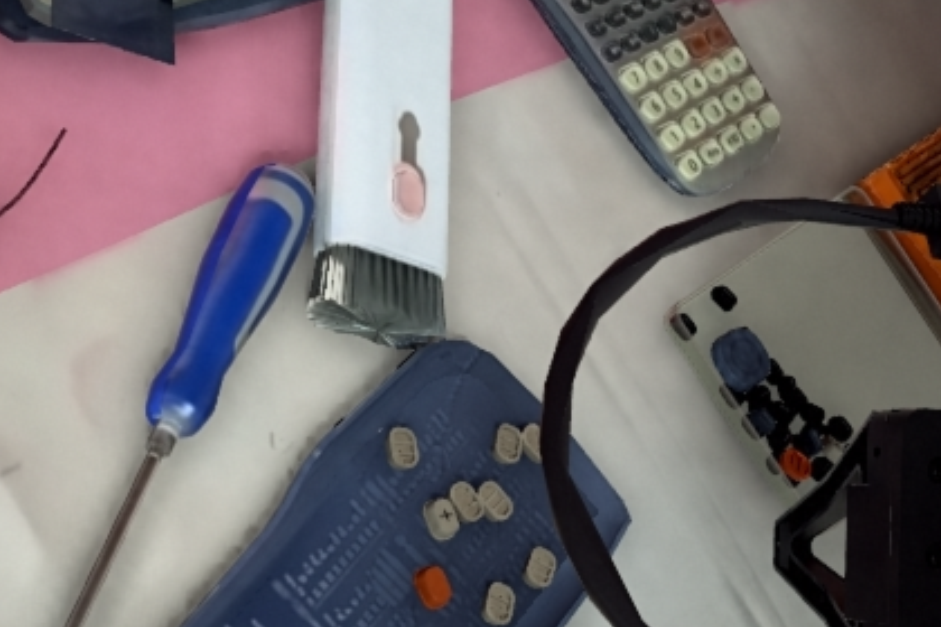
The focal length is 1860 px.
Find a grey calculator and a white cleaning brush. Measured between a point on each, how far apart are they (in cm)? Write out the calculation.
Grey calculator: pixel (623, 34), depth ≈ 62.9 cm
White cleaning brush: pixel (377, 79), depth ≈ 52.4 cm
Gap across the image ≈ 7.4 cm
Depth gap = 62.9 - 52.4 = 10.5 cm
Straight-line distance = sqrt(gap across the image^2 + depth gap^2) = sqrt(7.4^2 + 10.5^2) = 12.8 cm
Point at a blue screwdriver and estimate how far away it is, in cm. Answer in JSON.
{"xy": [249, 287], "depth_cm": 48.1}
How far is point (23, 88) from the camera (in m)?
0.484
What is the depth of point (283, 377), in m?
0.499
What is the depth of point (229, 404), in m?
0.485
